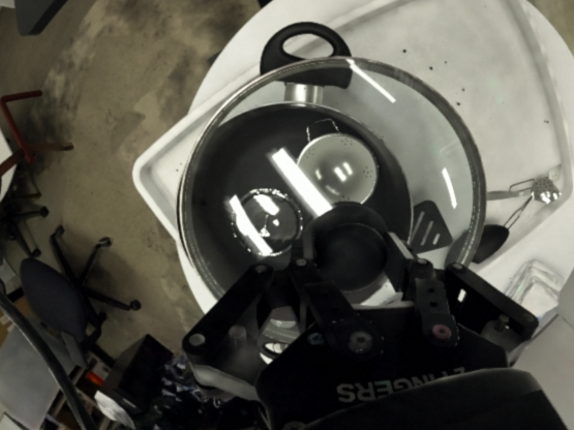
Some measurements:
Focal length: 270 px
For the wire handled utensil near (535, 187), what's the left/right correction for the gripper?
That's 37.8 cm to the right.
